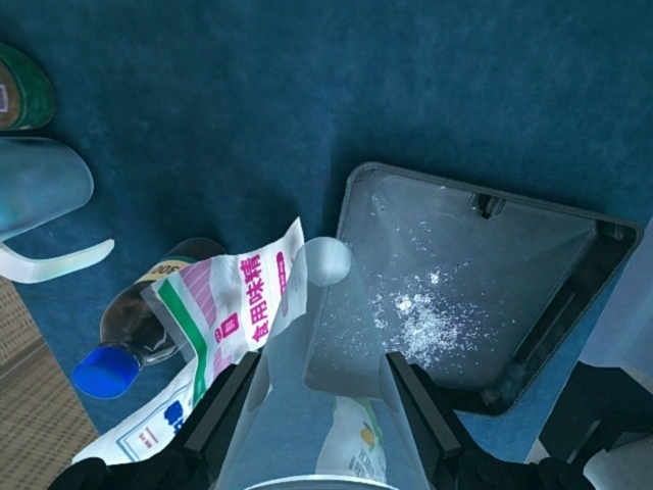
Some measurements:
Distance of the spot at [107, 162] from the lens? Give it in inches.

9.9 inches

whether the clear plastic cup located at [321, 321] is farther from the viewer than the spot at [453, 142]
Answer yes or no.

no

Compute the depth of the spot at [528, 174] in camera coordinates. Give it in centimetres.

25.6 centimetres

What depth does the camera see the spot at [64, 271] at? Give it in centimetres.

21.3 centimetres

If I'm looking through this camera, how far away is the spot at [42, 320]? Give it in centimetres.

32.9 centimetres

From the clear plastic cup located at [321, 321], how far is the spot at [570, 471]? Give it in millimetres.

76 millimetres

